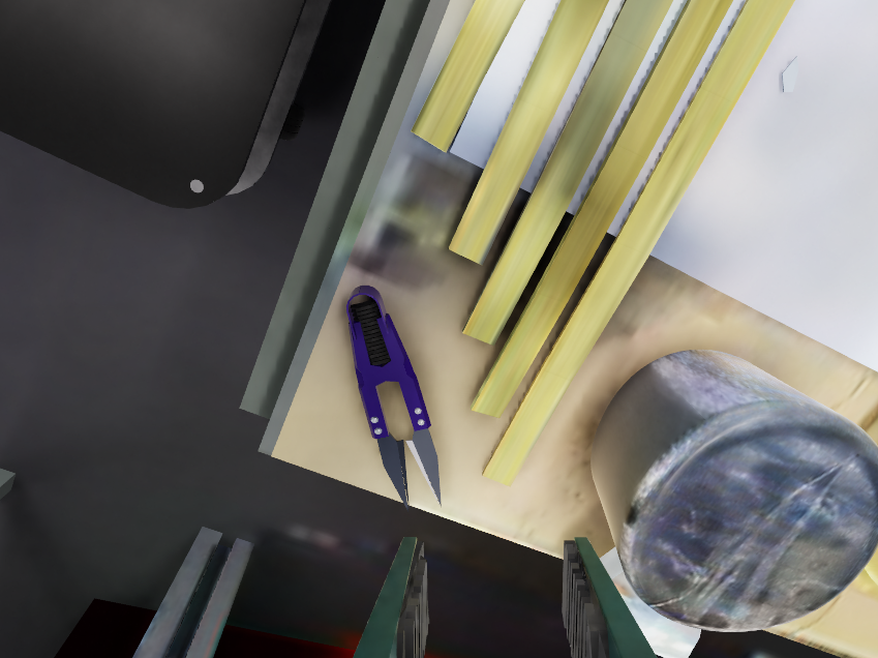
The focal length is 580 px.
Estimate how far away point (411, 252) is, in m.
0.23
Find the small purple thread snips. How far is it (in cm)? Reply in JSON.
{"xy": [379, 363], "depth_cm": 23.7}
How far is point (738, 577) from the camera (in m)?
0.22
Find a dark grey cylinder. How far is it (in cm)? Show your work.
Location: (713, 525)
Opposite edges: (655, 360), (804, 615)
Span in the image = sqrt((804 - 655)**2 + (615 - 360)**2) = 295 px
Actual span ~ 11.6 cm
Depth = focal length * actual span / span in the image = 580 * 11.6 / 295 = 22.8 cm
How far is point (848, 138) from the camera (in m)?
0.22
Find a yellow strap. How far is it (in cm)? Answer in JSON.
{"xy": [470, 64], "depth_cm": 19.9}
